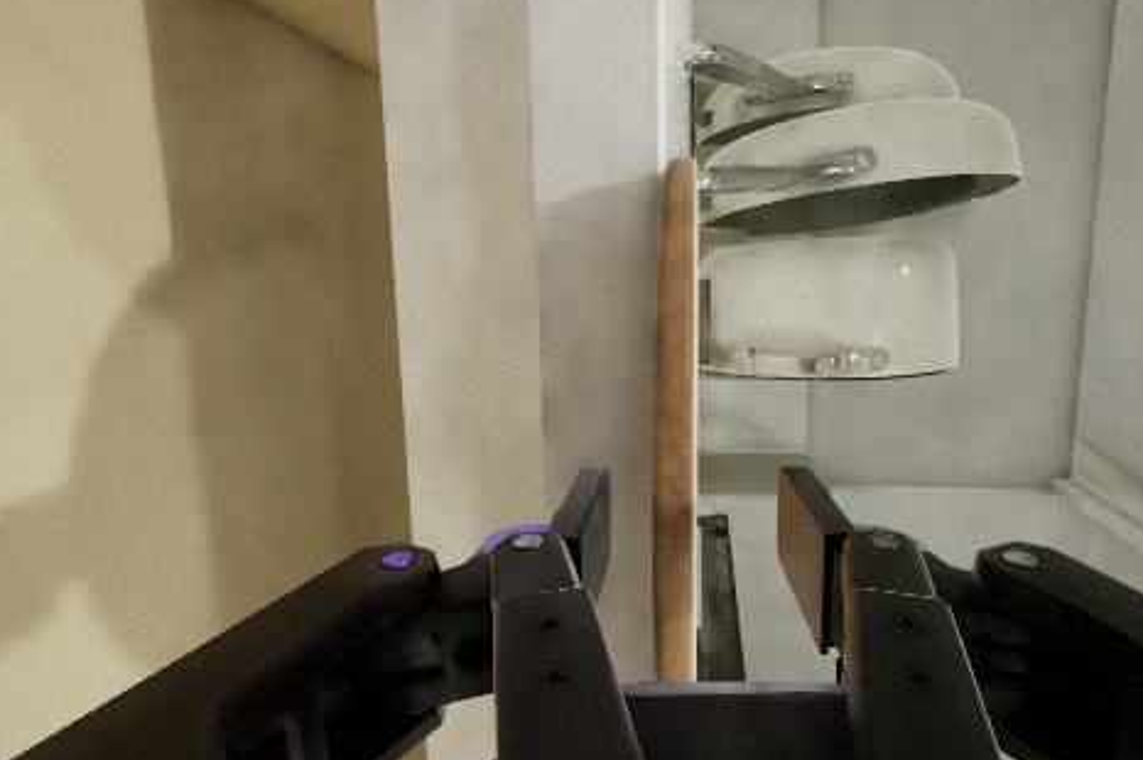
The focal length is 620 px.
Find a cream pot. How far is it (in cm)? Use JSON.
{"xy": [820, 288], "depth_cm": 52.7}
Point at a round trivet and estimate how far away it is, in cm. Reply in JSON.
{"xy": [678, 288], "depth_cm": 13.6}
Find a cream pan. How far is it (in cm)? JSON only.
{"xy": [867, 150], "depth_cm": 47.6}
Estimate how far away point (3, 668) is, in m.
0.173
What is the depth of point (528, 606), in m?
0.074
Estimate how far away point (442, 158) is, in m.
0.212
